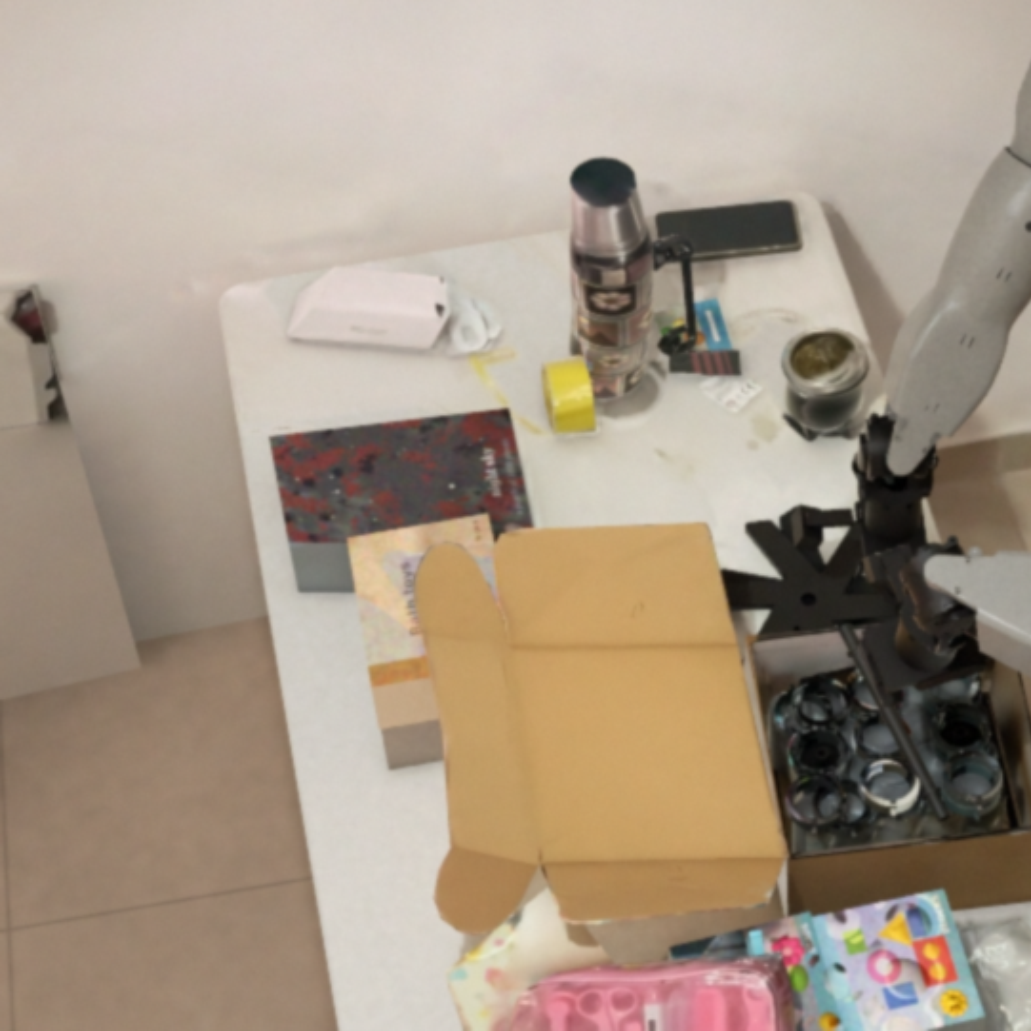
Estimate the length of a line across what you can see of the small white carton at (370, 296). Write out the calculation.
Physical span ≈ 8.7 cm
Edge pixels: (366, 344), (373, 270)
Span in the image = √((373 − 366)² + (344 − 270)²) = 74 px
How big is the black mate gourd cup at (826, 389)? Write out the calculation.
Physical span ≈ 11.4 cm
Edge pixels: (826, 328), (826, 430)
Span in the image = 430 − 328 = 102 px
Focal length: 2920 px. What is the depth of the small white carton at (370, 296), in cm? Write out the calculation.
Distance = focal length × physical span ÷ span in the image = 2920 × 8.7 ÷ 74 = 343.3 cm
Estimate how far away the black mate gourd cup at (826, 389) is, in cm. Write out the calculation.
Distance = focal length × physical span ÷ span in the image = 2920 × 11.4 ÷ 102 = 326.4 cm
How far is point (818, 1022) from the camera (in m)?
2.709
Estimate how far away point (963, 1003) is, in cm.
272.3
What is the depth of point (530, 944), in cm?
271.2
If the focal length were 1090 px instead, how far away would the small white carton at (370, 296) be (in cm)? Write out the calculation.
Distance = focal length × physical span ÷ span in the image = 1090 × 8.7 ÷ 74 = 128.1 cm
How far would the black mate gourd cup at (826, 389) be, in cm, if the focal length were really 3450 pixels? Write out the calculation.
Distance = focal length × physical span ÷ span in the image = 3450 × 11.4 ÷ 102 = 385.6 cm
